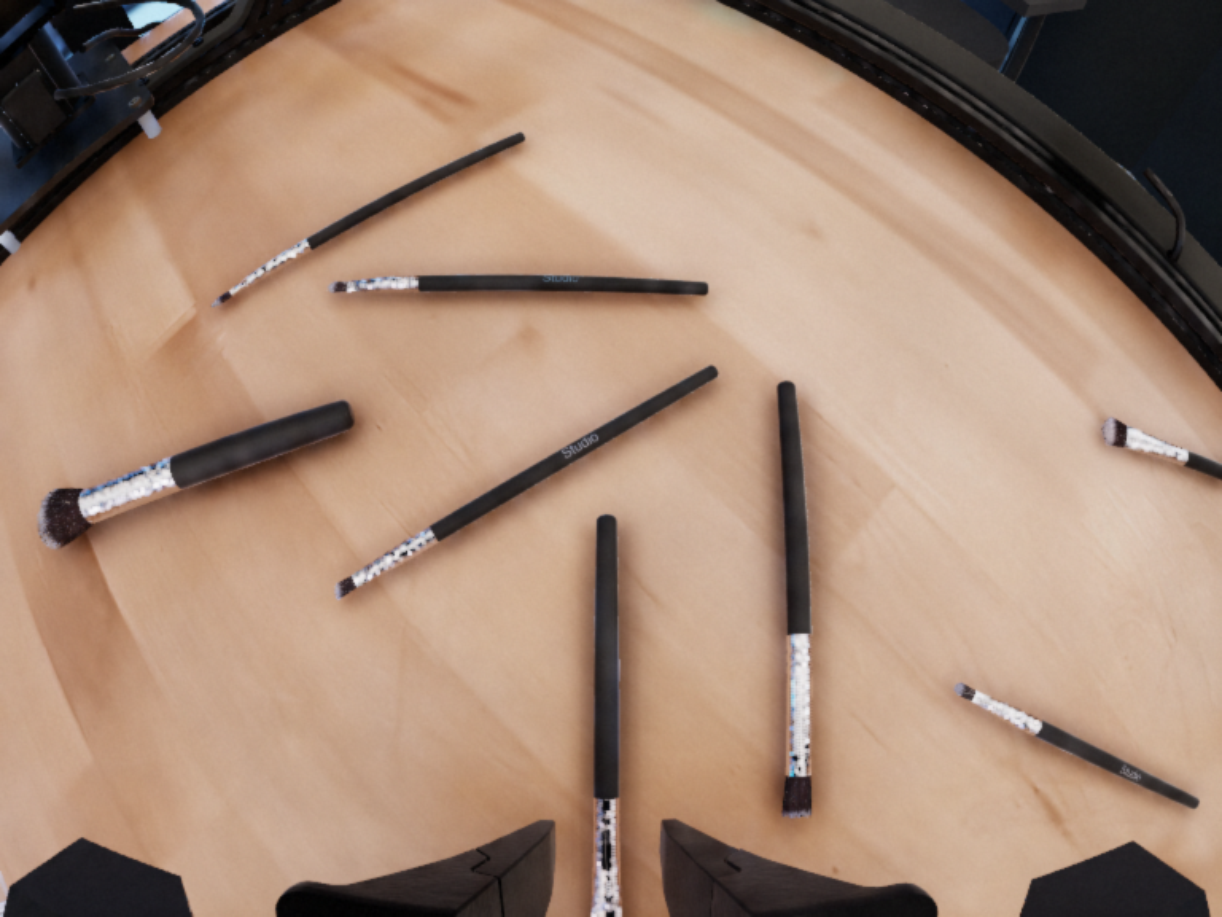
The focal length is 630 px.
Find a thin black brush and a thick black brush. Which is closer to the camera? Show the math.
Thin black brush: at (691, 386), depth ~ 20.3 cm
Thick black brush: at (163, 476), depth ~ 18.2 cm
Compare the depths: 18.2 < 20.3
Closer to the camera: thick black brush
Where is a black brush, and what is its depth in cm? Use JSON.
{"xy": [610, 688], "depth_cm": 16.7}
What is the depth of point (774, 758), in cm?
16.6
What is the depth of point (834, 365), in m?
0.211
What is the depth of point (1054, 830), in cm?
15.0
